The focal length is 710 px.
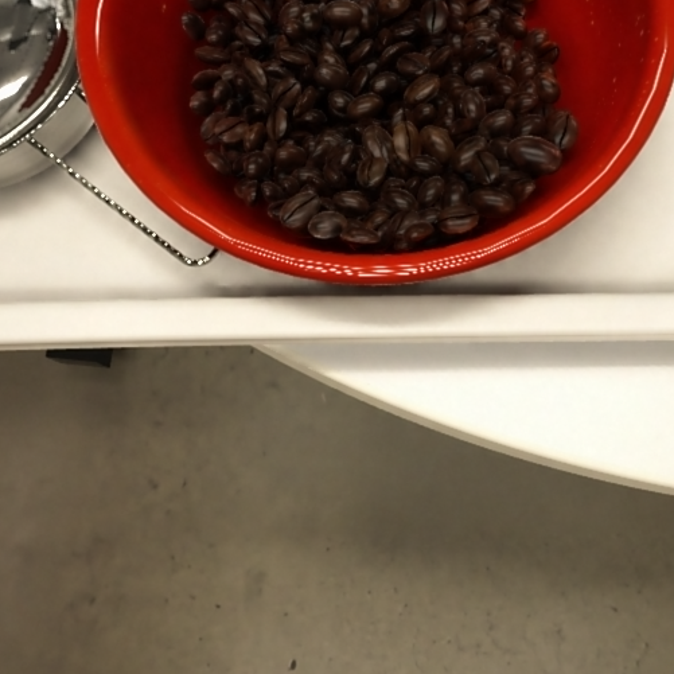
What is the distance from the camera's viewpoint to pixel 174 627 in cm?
93.1

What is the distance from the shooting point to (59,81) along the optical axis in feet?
0.736

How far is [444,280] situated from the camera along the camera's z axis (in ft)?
0.731

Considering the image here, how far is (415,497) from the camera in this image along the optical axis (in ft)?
3.031

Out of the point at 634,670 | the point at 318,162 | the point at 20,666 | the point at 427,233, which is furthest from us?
the point at 20,666

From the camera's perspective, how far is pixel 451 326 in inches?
7.63

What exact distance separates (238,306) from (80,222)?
7.7cm

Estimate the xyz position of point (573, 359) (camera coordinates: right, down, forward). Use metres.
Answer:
(0.074, 0.007, 0.216)

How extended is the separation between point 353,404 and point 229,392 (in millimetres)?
169

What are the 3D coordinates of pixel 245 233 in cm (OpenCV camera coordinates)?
(-2.2, -2.6, 17.8)

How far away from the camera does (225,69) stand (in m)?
0.222

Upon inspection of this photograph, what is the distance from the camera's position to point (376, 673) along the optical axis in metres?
0.883

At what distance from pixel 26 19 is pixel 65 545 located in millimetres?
872

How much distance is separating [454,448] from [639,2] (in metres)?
0.785

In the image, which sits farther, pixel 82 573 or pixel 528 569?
pixel 82 573

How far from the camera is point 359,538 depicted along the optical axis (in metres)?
0.922

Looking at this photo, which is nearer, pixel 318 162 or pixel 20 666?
pixel 318 162
